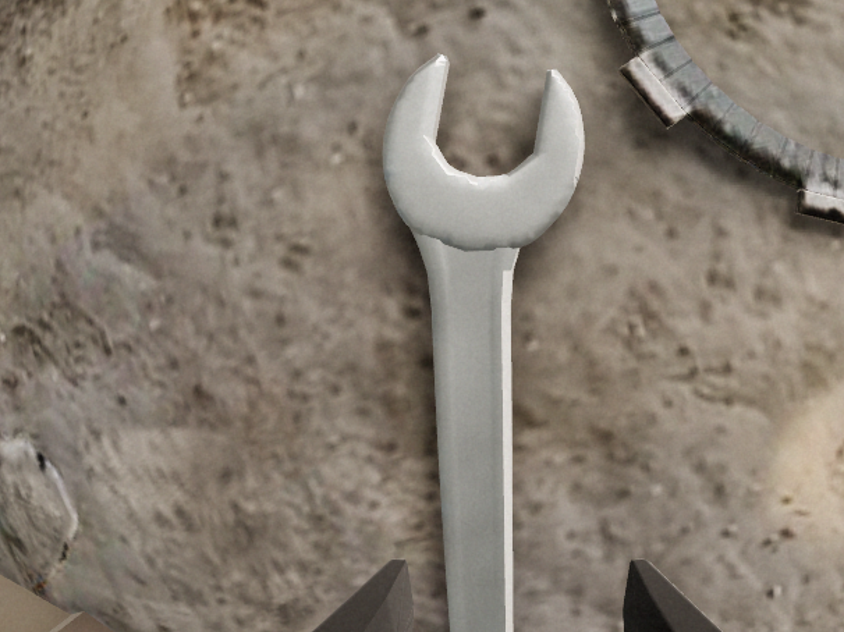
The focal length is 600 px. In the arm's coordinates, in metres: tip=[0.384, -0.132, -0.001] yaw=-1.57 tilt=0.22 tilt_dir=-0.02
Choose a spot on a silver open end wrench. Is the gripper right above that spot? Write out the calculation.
Silver open end wrench: at (428, 192)
Where the gripper would land: (518, 505)
Gap right in the picture ~ -0.019 m
Gap up in the picture ~ 0.073 m
Picture right, in the arm's axes = (cos(yaw), sin(yaw)) = (cos(-1.57), sin(-1.57)) = (0.001, -1.000)
Picture up, in the arm's axes = (-sin(yaw), cos(yaw)) = (1.000, 0.001)
Move = gap right * picture right + gap up * picture up = -0.019 * (0.001, -1.000) + 0.073 * (1.000, 0.001) = (0.073, 0.019) m
New position = tip + move = (0.384, -0.132) + (0.073, 0.019) = (0.457, -0.113) m
Length of the move = sqrt(0.073**2 + 0.019**2) = 0.075 m
Lined up (within 0.02 m)? 0.075 >= 0.02, so no
